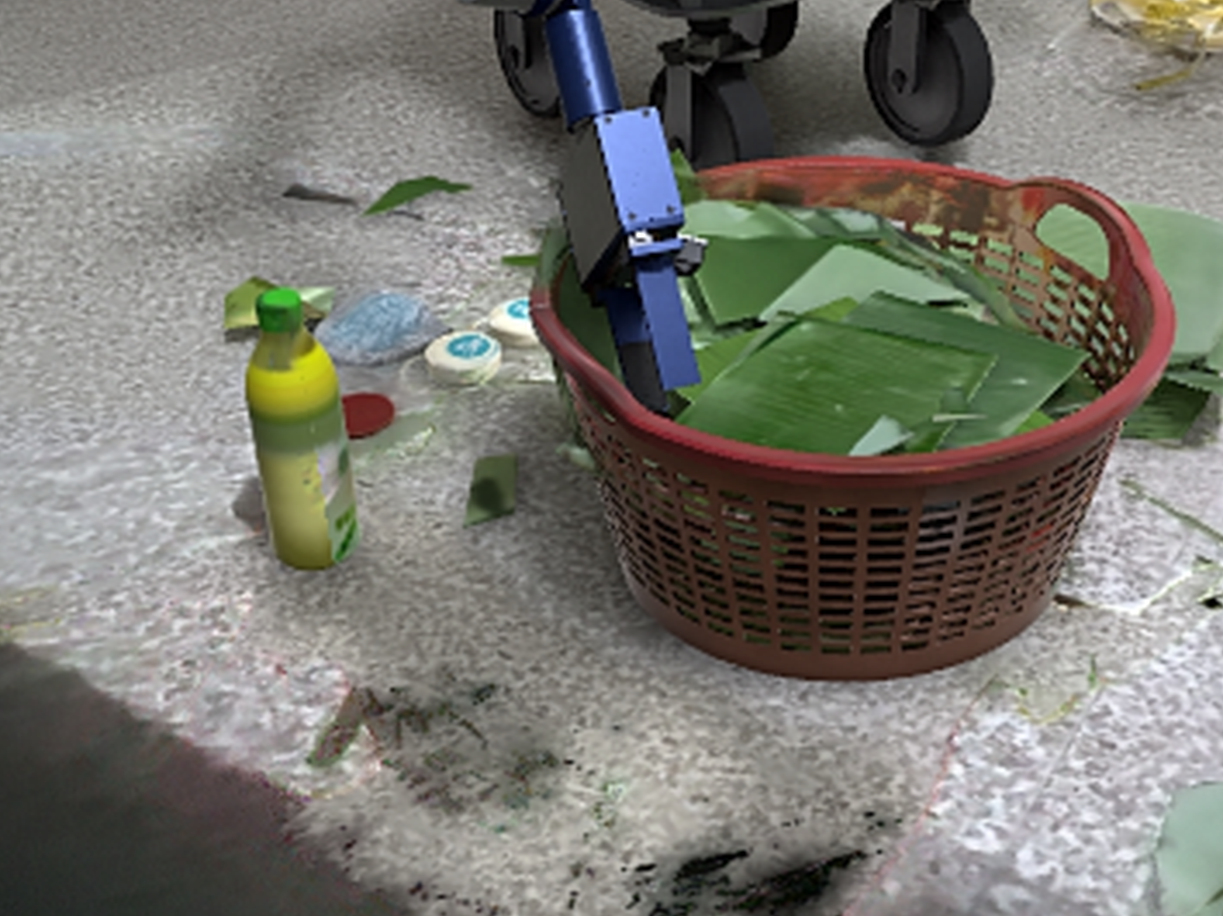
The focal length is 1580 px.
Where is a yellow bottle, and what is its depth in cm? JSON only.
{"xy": [309, 499], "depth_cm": 120.2}
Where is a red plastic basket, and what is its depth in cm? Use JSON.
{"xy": [782, 184], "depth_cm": 133.3}
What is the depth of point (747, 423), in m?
1.097
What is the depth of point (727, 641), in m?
1.117
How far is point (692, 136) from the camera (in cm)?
165.4
